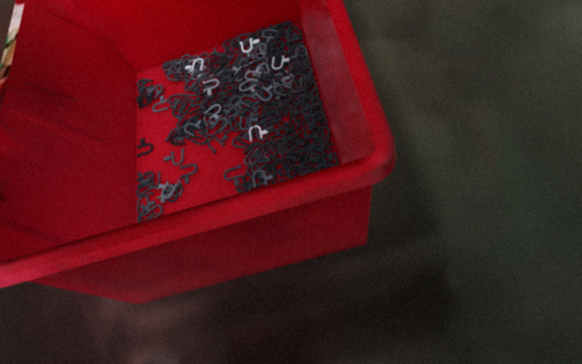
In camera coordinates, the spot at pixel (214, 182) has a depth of 78 centimetres.
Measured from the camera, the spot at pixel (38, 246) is 57 centimetres away.
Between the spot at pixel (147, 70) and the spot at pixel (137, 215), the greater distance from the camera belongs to the spot at pixel (147, 70).
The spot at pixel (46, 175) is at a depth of 62 centimetres.
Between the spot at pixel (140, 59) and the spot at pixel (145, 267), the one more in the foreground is the spot at pixel (145, 267).
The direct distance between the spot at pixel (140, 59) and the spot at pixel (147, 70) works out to 3 centimetres.
